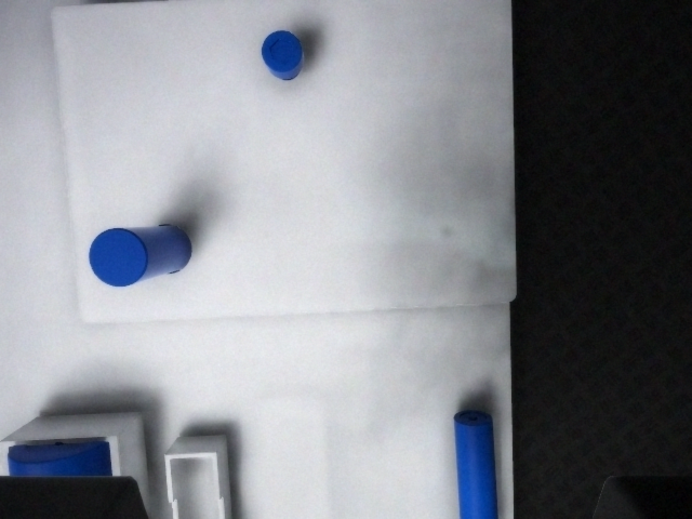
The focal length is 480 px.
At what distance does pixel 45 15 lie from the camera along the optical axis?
0.170 meters

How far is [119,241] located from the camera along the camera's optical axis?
127mm

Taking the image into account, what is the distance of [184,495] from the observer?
0.590 ft

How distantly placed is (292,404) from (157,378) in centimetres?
5.2

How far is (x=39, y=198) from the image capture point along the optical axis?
17.5 cm

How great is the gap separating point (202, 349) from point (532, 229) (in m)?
0.134

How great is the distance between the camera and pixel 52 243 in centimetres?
17.7

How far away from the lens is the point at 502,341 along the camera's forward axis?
0.595 ft

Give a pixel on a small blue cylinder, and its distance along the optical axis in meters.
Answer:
(278, 50), 0.145 meters

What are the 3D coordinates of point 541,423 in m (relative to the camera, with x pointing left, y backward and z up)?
(-0.078, -0.191, -0.066)

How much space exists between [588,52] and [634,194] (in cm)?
5.6

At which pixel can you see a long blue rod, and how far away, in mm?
[474,444], 170 mm

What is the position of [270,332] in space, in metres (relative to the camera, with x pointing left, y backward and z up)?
(0.028, -0.180, -0.027)

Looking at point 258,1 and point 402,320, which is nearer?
point 258,1

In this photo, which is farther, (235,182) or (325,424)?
(325,424)

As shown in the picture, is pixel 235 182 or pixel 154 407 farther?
pixel 154 407

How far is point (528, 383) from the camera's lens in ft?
0.623

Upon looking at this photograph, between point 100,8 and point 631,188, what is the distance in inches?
7.88

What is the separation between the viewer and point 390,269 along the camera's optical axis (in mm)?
165
